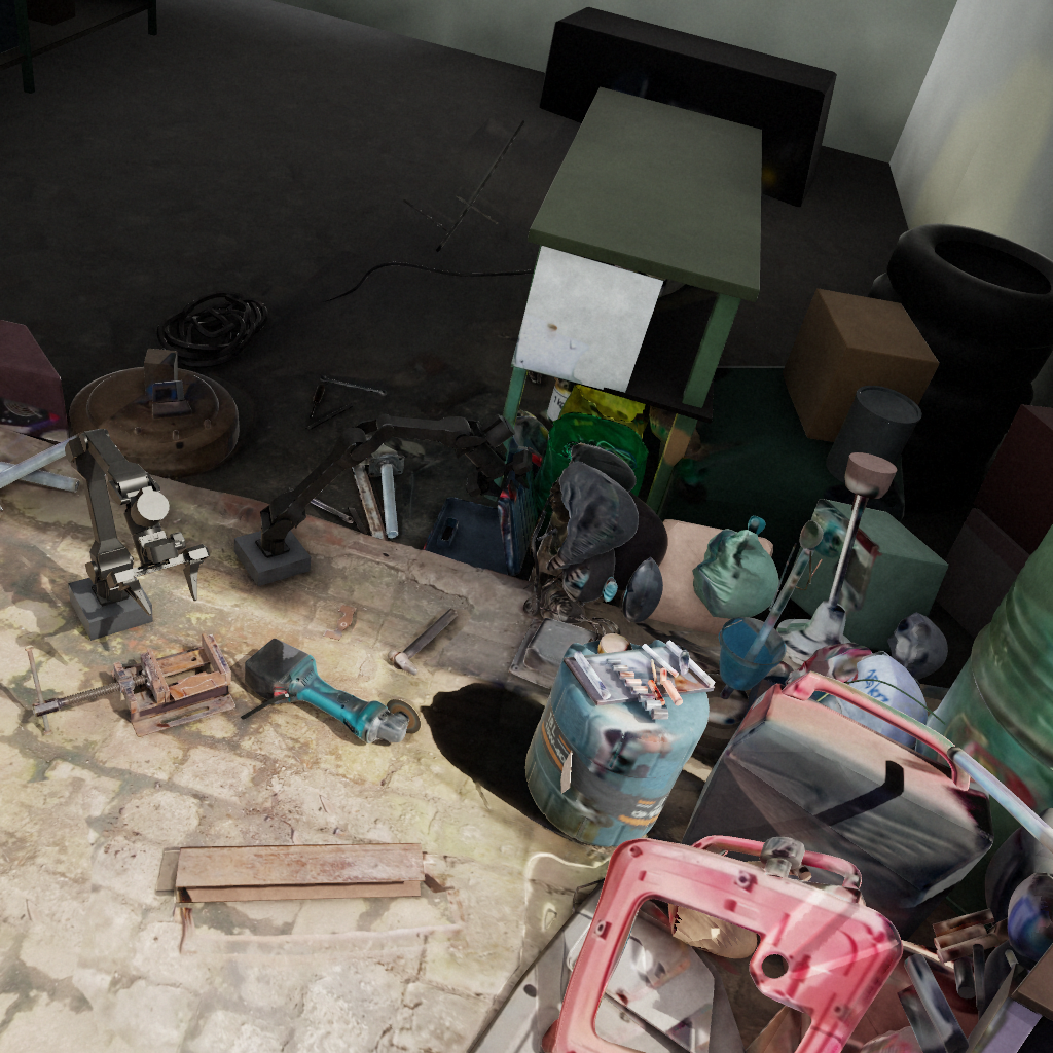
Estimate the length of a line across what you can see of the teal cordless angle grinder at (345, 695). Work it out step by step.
True span: about 38.3 cm
Edge pixels: (244, 676), (414, 708)
Span in pixels = sqrt((414 - 244)^2 + (708 - 676)^2) = 173 px
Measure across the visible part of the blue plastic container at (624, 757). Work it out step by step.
True span: about 29.6 cm
Edge pixels: (541, 716), (674, 782)
Span in pixels = sqrt((674 - 541)^2 + (782 - 716)^2) = 148 px
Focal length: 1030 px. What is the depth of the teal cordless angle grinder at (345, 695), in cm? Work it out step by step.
Distance from the camera = focal length * true span / span in pixels = 1030 * 38.3 / 173 = 228.0 cm
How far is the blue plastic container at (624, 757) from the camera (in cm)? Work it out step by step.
Distance from the camera = focal length * true span / span in pixels = 1030 * 29.6 / 148 = 206.0 cm
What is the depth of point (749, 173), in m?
3.163
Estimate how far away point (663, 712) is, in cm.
190.9
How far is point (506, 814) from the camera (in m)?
2.158
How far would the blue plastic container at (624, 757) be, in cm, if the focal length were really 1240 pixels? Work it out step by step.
Distance from the camera = focal length * true span / span in pixels = 1240 * 29.6 / 148 = 248.0 cm
